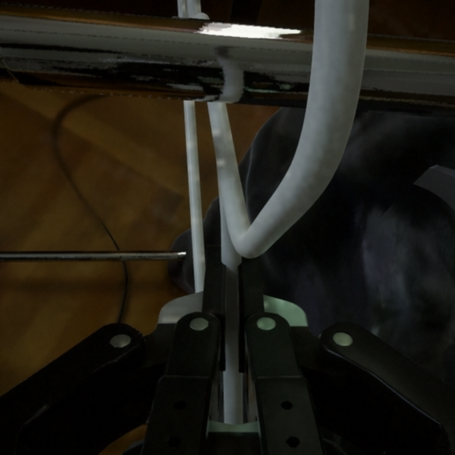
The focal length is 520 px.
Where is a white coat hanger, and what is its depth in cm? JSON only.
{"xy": [337, 117], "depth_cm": 6.7}
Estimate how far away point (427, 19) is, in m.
1.22
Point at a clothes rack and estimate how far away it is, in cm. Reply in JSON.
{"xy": [129, 39], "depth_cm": 13.0}
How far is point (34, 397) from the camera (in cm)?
11.4
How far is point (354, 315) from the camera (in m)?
0.39
